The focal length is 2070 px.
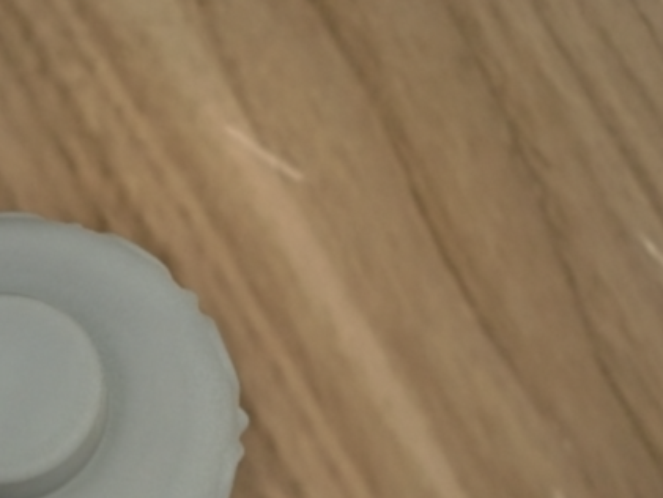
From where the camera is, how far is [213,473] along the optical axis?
0.265m

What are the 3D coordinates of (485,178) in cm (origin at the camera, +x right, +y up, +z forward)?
(2.3, 1.0, 30.3)

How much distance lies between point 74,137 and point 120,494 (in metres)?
0.063

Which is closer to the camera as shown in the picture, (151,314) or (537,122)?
(151,314)

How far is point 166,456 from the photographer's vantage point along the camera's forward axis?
0.864 ft

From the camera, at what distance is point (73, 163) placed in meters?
0.300

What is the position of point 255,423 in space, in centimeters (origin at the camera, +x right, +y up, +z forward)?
(-1.0, -2.4, 28.5)

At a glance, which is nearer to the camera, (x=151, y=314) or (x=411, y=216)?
(x=151, y=314)

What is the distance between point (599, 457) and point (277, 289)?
0.051m

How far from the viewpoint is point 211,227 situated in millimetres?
297

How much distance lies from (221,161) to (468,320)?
43 millimetres

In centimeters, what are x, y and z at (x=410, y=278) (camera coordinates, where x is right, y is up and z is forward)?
(1.1, -0.4, 29.6)

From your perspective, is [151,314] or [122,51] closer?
[151,314]

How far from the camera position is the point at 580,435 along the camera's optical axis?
28.7cm

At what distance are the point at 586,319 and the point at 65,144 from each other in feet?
0.260

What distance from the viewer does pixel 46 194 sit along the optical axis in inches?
11.70

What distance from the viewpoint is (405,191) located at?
11.88 inches

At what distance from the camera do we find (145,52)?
30.8cm

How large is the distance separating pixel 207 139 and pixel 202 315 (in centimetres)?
3.6

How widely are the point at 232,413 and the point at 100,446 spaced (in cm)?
1.9

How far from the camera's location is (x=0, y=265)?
0.273m
